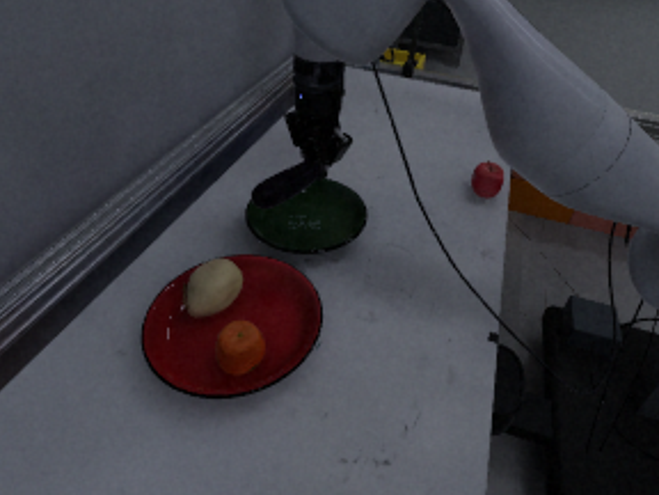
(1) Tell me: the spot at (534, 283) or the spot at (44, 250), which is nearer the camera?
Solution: spot at (44, 250)
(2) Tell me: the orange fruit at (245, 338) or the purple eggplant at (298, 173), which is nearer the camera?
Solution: orange fruit
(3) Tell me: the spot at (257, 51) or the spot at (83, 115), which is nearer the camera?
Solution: spot at (83, 115)
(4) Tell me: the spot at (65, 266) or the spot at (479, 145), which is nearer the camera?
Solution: spot at (65, 266)
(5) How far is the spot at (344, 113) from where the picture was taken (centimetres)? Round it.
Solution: 121
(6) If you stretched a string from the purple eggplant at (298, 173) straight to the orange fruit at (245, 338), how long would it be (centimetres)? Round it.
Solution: 27
